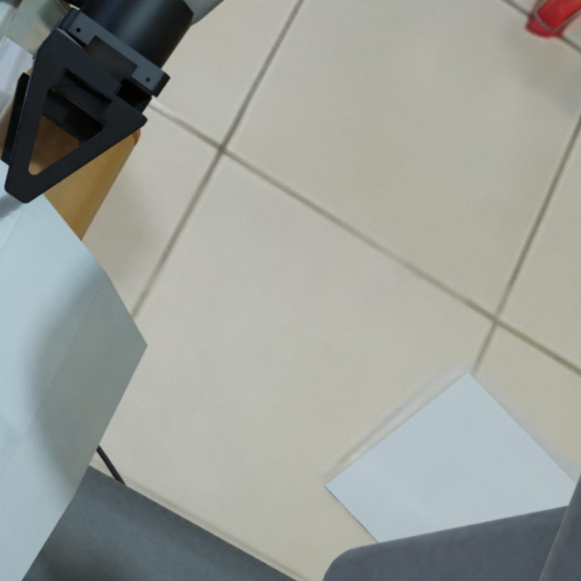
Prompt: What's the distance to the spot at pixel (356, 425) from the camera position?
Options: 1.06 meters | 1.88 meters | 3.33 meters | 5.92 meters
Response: 1.88 meters

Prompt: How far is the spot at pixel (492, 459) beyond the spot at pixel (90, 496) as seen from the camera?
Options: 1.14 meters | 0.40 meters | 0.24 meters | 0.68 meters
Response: 0.40 meters

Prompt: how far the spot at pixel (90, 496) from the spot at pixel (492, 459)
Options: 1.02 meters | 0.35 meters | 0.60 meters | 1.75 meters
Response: 0.60 meters

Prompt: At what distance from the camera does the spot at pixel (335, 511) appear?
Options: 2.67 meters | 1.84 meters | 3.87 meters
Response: 1.84 meters

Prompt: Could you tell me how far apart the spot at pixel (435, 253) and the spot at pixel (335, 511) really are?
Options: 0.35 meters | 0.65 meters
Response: 0.35 meters

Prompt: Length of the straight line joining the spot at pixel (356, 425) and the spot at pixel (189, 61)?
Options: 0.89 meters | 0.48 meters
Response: 0.48 meters

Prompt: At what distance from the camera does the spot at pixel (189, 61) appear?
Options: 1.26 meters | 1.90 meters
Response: 1.90 meters

